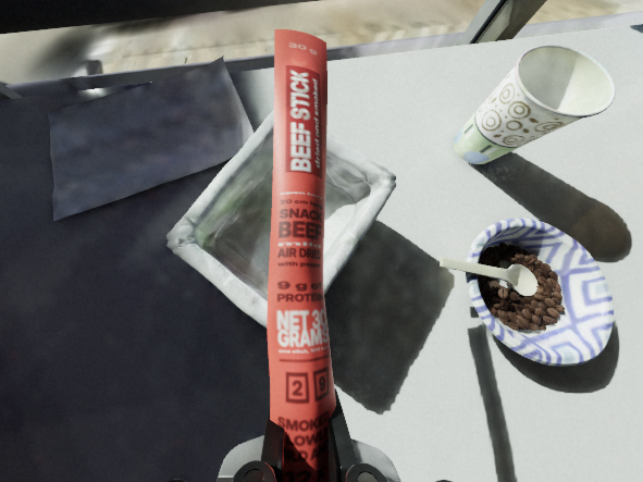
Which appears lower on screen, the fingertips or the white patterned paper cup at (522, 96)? the fingertips
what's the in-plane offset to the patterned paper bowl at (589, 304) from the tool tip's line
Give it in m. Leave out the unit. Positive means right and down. +0.315, -0.007
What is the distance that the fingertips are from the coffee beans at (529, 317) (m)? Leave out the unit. 0.302
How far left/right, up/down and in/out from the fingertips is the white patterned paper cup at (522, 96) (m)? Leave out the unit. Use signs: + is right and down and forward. +0.218, -0.217, +0.099
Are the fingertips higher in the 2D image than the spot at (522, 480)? yes
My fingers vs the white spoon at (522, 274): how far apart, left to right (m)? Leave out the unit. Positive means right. +0.272
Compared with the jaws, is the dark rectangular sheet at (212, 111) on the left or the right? left
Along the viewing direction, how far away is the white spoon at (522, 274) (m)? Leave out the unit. 0.275
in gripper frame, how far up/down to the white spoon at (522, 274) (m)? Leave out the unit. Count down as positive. -0.035
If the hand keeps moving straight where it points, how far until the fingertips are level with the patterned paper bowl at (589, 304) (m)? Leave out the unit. 0.143
